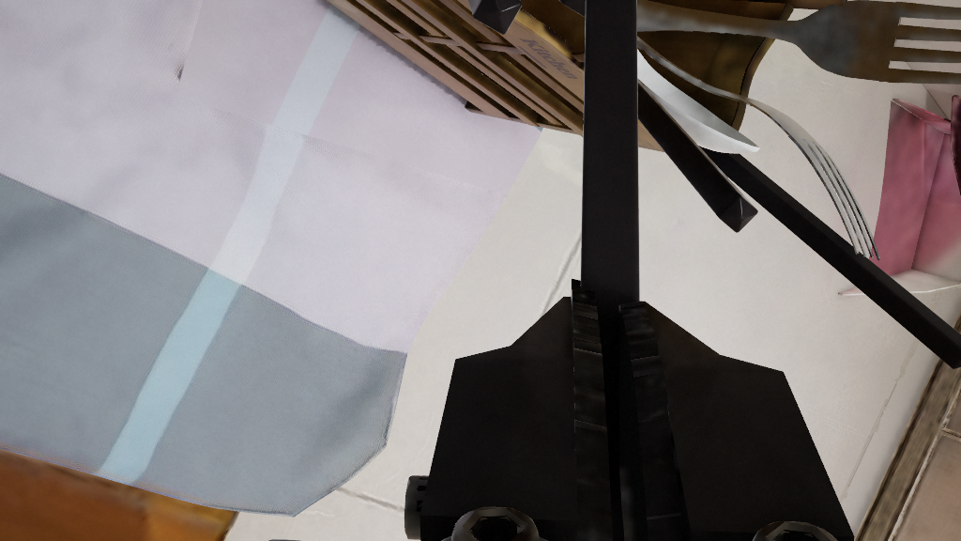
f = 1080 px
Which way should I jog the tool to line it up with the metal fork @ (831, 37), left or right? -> right
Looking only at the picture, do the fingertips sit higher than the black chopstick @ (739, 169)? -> no
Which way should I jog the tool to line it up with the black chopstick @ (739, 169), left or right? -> right
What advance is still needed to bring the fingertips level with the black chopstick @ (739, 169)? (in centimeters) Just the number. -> 22.1
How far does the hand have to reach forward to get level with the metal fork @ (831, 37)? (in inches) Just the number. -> 9.7
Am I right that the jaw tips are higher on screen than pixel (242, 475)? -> yes
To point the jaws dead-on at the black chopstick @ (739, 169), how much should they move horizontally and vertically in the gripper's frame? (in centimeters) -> 5.3 to the right; 3.9 down
